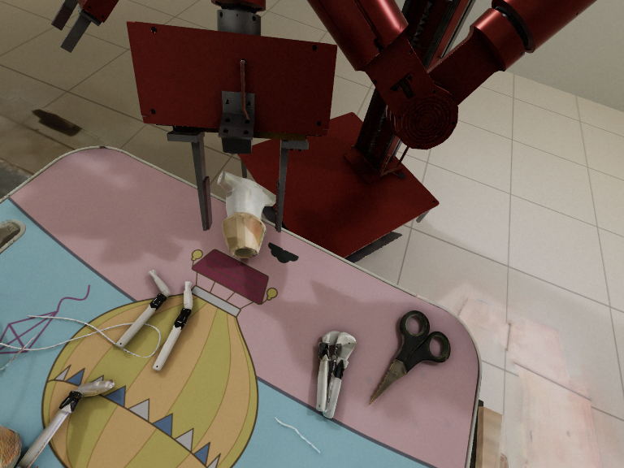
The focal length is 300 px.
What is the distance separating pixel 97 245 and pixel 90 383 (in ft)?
0.51

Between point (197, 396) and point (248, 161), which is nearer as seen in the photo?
point (197, 396)

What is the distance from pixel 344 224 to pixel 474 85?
0.71m

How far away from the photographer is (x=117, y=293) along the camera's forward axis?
33.2cm

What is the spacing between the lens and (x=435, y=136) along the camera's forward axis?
0.32 metres

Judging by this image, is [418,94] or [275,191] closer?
[418,94]

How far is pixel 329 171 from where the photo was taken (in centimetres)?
113.7

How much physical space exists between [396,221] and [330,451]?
2.836ft

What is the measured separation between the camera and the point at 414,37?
2.511ft

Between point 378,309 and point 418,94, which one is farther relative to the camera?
point 378,309

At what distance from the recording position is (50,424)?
0.831 ft

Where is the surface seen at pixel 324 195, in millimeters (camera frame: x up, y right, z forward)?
(139, 45, 1077)

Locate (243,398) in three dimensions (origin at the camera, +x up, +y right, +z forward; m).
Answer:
(-0.164, -0.068, 0.298)

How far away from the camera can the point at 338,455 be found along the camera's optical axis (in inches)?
11.24

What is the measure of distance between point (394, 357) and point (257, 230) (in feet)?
0.70

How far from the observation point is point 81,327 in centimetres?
31.0

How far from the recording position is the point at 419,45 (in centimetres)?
78.9
